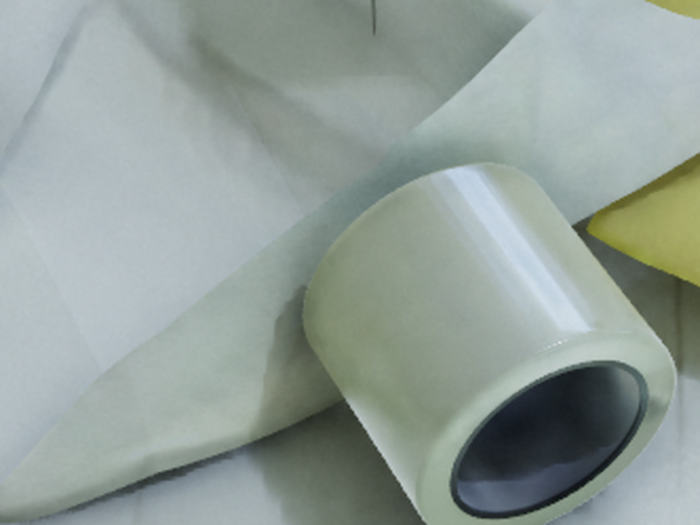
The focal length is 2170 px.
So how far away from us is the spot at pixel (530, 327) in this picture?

390 mm.

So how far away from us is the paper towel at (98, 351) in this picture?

458 mm.

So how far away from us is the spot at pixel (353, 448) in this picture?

445 mm.

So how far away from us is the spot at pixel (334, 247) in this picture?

417 mm.

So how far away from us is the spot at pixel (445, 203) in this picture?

411 mm.

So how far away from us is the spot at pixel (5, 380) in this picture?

455 mm.

